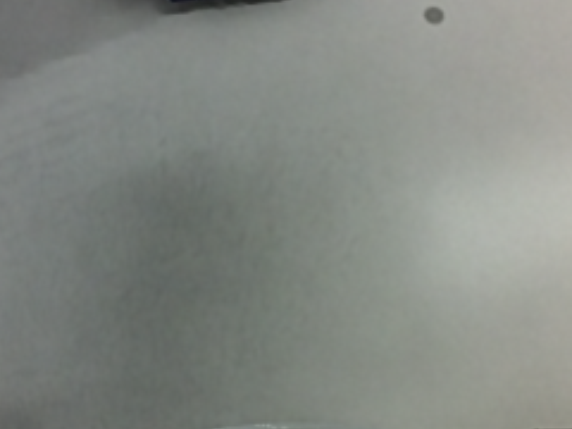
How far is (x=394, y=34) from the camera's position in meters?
0.129

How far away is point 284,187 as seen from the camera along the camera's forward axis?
12.5cm

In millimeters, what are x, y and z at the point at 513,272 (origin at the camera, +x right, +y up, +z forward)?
(44, -11, 115)

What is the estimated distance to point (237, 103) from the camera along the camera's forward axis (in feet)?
0.429

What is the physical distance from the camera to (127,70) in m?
0.136

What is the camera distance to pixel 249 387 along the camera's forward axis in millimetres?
117

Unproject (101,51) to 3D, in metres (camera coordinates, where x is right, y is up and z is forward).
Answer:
(-0.043, 0.038, 0.139)

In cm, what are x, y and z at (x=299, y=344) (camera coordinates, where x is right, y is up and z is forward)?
(0.3, -2.5, 11.8)

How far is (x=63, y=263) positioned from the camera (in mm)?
128

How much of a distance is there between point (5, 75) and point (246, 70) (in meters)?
0.061

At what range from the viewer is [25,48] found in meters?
0.142

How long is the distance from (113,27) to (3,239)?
0.055 metres

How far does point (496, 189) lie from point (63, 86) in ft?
0.322

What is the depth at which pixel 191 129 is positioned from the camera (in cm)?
13.1

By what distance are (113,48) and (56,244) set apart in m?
0.047

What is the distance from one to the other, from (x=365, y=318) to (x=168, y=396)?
42 millimetres

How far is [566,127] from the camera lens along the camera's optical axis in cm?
12.0

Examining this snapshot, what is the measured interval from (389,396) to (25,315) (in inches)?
3.09
